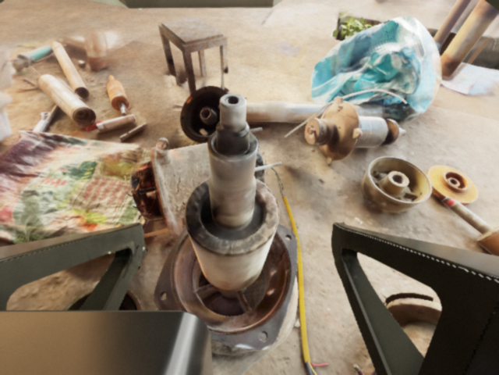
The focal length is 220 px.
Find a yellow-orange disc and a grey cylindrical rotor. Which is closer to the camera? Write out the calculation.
Yellow-orange disc: at (442, 185), depth ≈ 89.4 cm
Grey cylindrical rotor: at (224, 230), depth ≈ 23.4 cm
Depths: 23.4 < 89.4
Closer: grey cylindrical rotor
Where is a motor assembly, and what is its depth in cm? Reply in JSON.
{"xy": [356, 130], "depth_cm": 82.7}
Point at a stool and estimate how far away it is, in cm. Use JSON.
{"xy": [197, 38], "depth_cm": 100.5}
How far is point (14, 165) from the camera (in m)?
0.886
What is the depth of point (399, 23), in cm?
103.4
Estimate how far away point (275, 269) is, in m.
0.430
